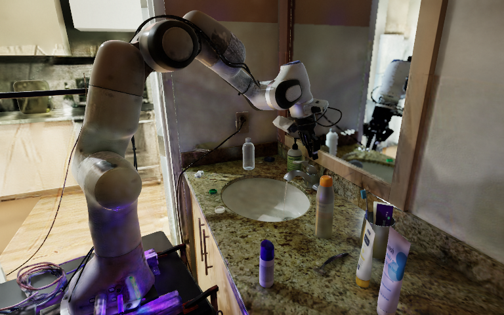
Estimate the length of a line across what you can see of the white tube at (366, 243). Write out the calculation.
Real span ≈ 14.4 cm
Endpoints: (363, 280), (368, 221)
Apparent span = √((368 - 363)² + (280 - 221)²) = 59 px
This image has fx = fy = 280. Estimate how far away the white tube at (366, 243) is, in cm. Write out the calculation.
Depth = focal length · real span / apparent span = 280 · 14.4 / 59 = 68.3 cm
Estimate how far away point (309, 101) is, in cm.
93.8
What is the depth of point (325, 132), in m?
1.197
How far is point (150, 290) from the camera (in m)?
0.744
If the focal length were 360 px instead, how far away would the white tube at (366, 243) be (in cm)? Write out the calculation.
Depth = focal length · real span / apparent span = 360 · 14.4 / 59 = 87.9 cm
